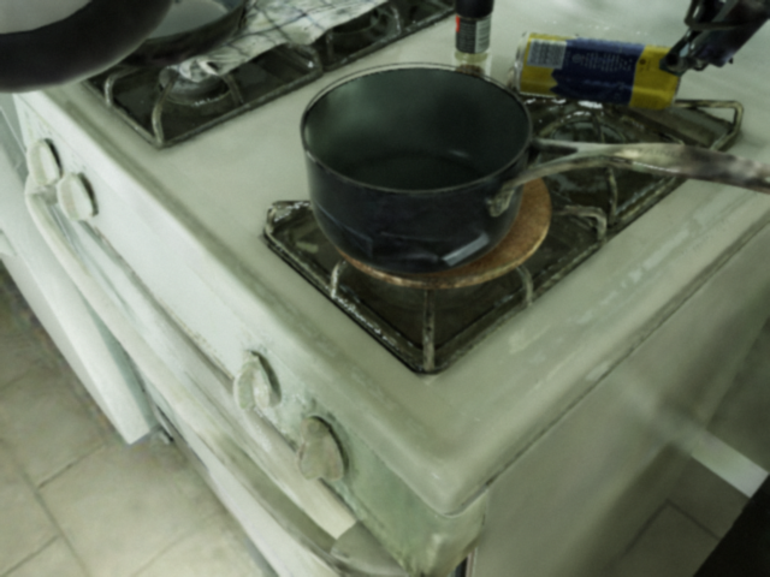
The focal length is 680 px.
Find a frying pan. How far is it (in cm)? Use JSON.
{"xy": [212, 36], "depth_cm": 71.0}
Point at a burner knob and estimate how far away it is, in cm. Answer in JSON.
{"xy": [249, 390], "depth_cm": 56.3}
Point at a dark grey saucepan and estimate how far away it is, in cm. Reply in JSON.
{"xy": [373, 196], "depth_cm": 43.9}
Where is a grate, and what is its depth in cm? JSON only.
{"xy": [122, 72], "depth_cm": 73.4}
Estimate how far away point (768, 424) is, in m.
1.243
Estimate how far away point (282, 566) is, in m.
1.121
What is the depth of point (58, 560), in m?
1.334
